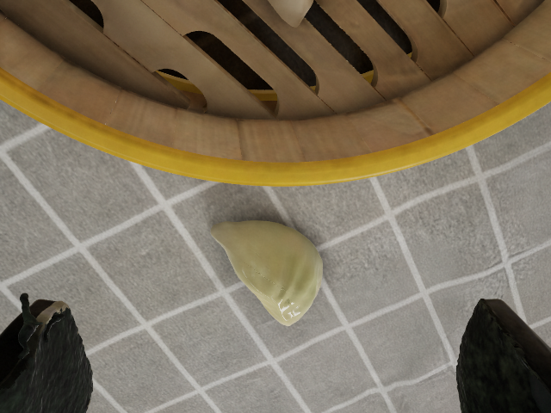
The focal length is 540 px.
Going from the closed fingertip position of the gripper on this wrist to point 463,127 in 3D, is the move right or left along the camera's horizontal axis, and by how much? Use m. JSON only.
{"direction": "right", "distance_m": 0.048}

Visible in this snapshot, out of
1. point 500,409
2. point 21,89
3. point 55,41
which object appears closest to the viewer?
point 500,409

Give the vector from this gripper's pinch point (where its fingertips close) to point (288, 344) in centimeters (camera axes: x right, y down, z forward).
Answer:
(0.7, 4.1, 15.3)

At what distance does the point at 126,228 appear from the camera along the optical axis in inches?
8.44

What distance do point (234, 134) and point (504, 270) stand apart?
0.150 meters

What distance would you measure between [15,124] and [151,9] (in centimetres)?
7.4

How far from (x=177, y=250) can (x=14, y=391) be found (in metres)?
0.145

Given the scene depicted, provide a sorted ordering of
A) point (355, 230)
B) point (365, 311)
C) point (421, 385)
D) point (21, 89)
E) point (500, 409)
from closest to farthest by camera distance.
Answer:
point (500, 409) < point (21, 89) < point (355, 230) < point (365, 311) < point (421, 385)

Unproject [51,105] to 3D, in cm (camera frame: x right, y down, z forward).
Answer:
(-5.0, -2.3, 12.1)

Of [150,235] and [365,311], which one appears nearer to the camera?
[150,235]

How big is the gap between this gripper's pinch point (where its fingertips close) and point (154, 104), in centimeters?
8.8

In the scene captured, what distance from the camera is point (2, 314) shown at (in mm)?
228

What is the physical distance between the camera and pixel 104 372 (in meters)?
0.250

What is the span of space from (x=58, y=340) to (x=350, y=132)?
9.9 cm

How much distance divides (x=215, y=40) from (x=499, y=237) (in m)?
0.143

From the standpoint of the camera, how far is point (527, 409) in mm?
79

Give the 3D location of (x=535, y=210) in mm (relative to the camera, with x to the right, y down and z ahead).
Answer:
(109, 2, 227)

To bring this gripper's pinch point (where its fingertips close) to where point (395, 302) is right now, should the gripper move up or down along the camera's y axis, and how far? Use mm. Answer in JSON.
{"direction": "down", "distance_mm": 21}

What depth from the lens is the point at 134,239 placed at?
0.713 feet

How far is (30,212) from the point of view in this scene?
20.6 cm

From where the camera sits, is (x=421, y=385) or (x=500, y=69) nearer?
(x=500, y=69)

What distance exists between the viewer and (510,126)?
0.676 ft

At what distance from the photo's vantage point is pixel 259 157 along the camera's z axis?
0.144m

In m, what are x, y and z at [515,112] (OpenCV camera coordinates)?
(0.060, -0.023, 0.134)

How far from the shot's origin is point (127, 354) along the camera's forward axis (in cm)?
24.6

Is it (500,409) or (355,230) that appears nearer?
(500,409)
